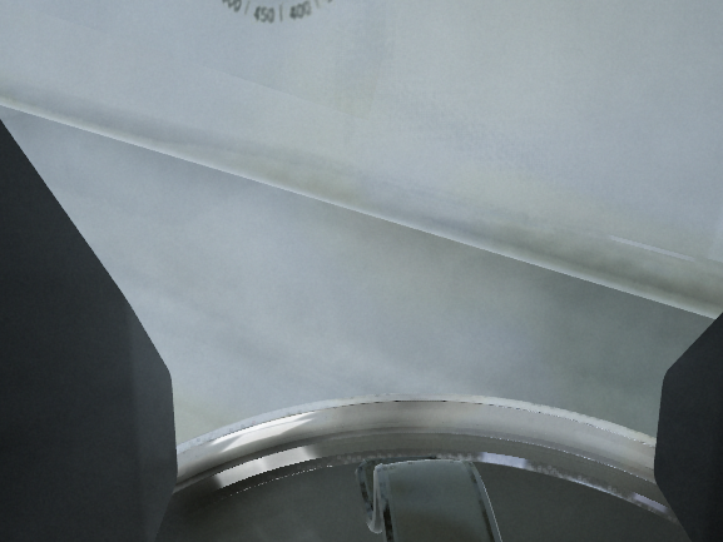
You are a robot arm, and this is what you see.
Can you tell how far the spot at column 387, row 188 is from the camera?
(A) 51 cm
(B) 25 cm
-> B
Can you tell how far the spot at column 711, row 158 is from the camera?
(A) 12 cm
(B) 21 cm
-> B
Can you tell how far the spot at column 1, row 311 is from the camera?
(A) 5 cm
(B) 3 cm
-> A
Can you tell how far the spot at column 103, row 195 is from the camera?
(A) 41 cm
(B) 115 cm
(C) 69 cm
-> A
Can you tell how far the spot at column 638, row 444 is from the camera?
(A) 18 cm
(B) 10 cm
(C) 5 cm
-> A
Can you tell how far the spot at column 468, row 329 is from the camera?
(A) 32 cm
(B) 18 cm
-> A
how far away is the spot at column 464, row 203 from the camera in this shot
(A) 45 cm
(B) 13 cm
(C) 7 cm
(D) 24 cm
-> D
